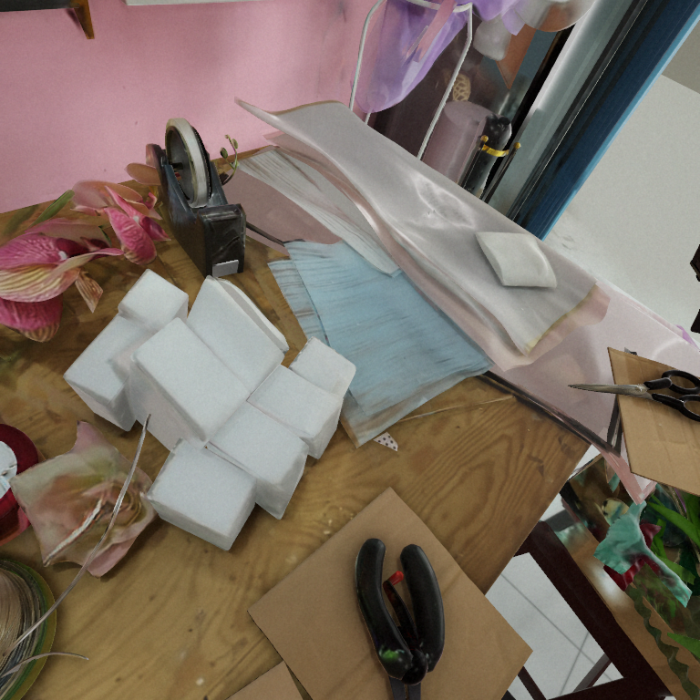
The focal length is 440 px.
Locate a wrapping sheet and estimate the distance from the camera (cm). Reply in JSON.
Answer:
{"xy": [376, 171], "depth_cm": 58.7}

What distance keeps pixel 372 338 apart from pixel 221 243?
184 mm

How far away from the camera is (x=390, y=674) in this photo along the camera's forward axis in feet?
0.896

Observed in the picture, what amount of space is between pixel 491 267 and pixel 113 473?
479mm

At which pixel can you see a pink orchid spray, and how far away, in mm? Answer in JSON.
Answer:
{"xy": [27, 295], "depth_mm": 333}

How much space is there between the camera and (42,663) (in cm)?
26.9

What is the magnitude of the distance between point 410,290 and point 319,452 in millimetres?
229

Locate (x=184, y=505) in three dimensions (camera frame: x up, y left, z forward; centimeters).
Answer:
(-10.0, 10.7, 28.6)

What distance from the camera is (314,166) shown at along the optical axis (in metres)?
0.546

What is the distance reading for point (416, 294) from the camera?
1.682 ft

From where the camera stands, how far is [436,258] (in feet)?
1.692

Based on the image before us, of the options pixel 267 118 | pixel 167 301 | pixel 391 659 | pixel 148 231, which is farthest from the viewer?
pixel 267 118

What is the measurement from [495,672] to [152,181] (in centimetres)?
55.3

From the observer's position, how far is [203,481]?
29.7cm

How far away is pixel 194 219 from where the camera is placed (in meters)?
0.462

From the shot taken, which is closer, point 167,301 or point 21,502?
point 21,502

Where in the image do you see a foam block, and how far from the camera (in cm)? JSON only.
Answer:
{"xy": [191, 373], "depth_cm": 29.5}

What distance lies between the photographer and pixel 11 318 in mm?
342

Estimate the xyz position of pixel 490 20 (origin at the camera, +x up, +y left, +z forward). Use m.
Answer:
(0.650, -0.278, 0.875)
